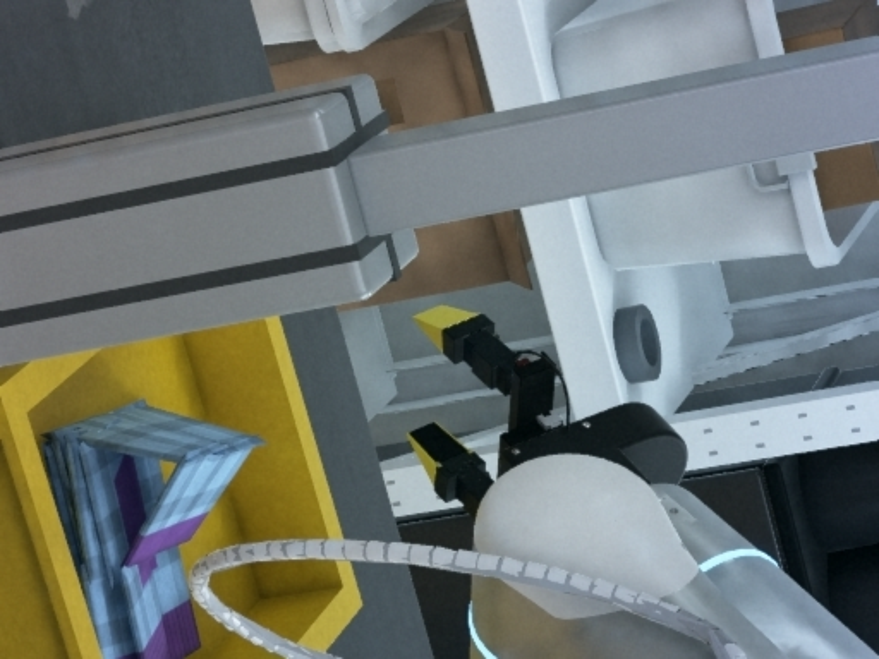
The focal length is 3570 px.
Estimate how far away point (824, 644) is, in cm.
187.3
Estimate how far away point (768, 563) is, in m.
1.935
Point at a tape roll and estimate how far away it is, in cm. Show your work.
Pixel: (644, 337)
Edges: (629, 305), (644, 382)
Apparent size = √((644 - 629)² + (382 - 305)²) = 78 px
True size ≈ 8.0 cm
Depth = focal length · true size / apparent size = 3570 · 8.0 / 78 = 366.2 cm
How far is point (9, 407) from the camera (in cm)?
190.9
